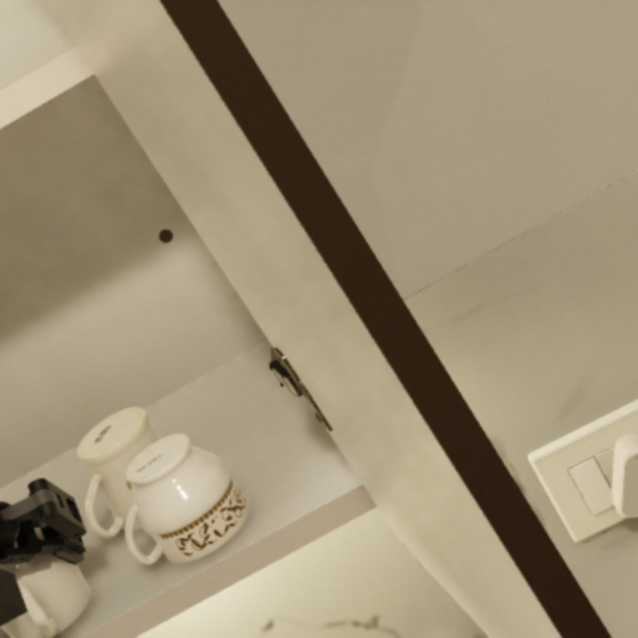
Input: Please report the distance between the lens and the white cup @ (184, 483). Tell me briefly.
Output: About 4.6 ft from the camera.
Input: Determine whether the white cup @ (184, 483) is wider than 0.45 ft.
Output: nope
